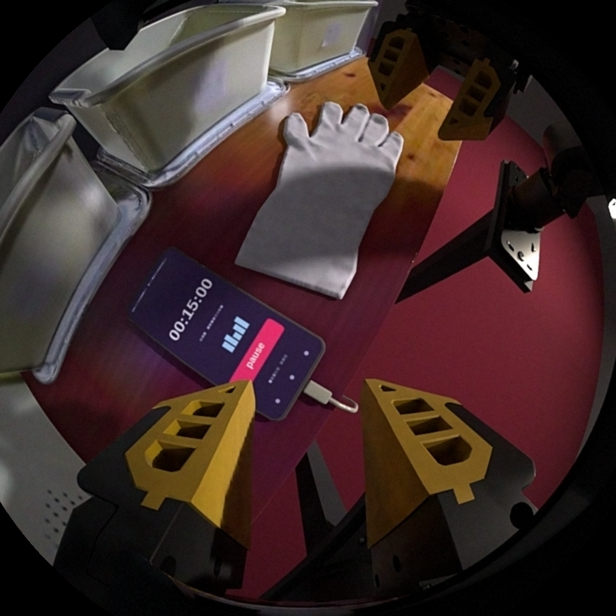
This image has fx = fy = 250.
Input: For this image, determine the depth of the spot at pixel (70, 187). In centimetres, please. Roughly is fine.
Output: From the lens, the spot at pixel (70, 187) is about 11 cm away.
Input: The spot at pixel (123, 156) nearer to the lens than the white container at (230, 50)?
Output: no
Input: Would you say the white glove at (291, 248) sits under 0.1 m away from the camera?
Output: no
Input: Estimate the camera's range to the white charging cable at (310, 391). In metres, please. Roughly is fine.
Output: Along the camera's viewing axis, the white charging cable at (310, 391) is 0.18 m out.
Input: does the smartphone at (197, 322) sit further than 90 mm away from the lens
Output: yes
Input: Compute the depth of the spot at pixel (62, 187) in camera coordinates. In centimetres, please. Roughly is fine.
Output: The spot at pixel (62, 187) sits 10 cm from the camera.
